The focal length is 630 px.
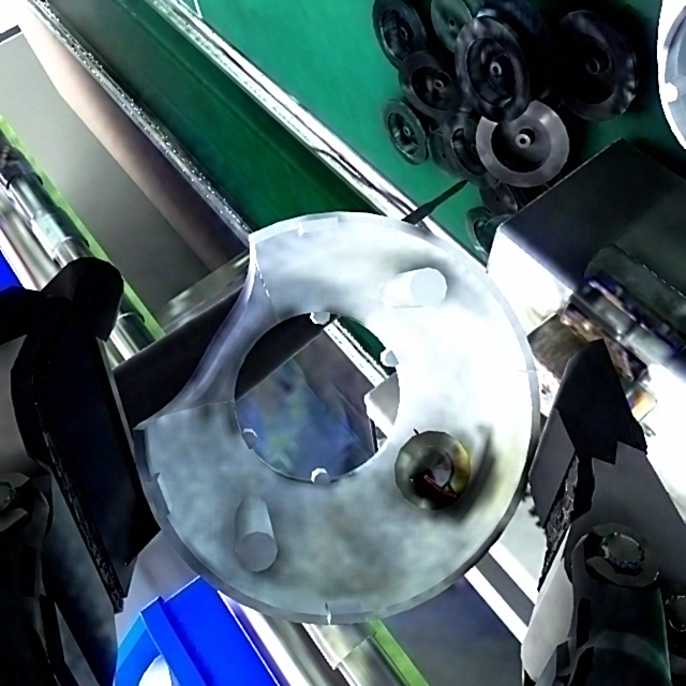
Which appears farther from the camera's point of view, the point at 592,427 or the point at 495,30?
the point at 495,30

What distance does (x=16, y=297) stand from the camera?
8.9 cm

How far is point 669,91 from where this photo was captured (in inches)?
5.21

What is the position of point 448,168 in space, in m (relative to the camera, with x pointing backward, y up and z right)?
(-0.356, 0.098, 0.060)

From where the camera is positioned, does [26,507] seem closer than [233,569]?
Yes

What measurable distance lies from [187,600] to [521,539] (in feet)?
0.80

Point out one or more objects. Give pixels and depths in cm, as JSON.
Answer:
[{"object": "dark round disc", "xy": [493, 49], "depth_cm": 25.3}, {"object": "empty housing", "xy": [289, 563], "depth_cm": 13.1}]

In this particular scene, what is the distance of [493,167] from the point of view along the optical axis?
0.29 metres

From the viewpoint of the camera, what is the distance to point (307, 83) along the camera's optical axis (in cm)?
46.2

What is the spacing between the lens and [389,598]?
0.12 meters

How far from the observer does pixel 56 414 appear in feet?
0.29

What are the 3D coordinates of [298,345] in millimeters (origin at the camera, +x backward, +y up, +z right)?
(-225, -1, -16)

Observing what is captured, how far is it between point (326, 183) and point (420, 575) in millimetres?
478

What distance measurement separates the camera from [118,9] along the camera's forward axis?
0.78 meters

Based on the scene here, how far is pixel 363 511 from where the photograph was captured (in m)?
0.14

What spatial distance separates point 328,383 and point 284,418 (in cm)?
25.8

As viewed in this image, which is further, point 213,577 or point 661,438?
point 661,438

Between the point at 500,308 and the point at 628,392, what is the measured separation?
0.392 feet
